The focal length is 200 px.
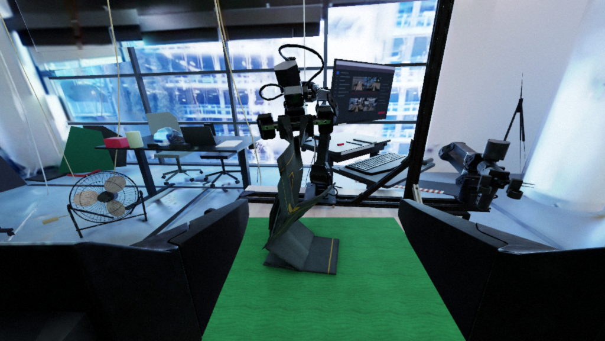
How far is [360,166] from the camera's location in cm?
112.3

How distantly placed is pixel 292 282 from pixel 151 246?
0.406 meters

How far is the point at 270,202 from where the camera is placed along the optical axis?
89.8cm

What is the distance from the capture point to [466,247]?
64 millimetres

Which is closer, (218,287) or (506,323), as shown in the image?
(506,323)

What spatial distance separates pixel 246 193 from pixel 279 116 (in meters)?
0.585

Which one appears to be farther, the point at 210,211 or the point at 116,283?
the point at 210,211

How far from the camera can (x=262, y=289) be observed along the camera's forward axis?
1.289ft

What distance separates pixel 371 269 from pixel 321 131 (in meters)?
0.331

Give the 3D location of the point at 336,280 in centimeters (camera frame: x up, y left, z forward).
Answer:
(-22.4, -6.9, 40.7)

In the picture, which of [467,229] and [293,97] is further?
[293,97]

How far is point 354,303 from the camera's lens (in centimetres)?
36.1

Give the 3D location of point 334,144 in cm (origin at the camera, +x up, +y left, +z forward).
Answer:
(16.6, -20.4, 129.4)

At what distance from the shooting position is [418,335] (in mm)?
313

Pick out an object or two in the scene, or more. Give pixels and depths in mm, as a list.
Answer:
- keyboard (374, 165): 1132 mm
- denim trousers (283, 237): 461 mm

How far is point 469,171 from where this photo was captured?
2.538 ft

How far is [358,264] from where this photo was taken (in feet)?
1.458

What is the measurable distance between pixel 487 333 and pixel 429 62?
79.3 centimetres
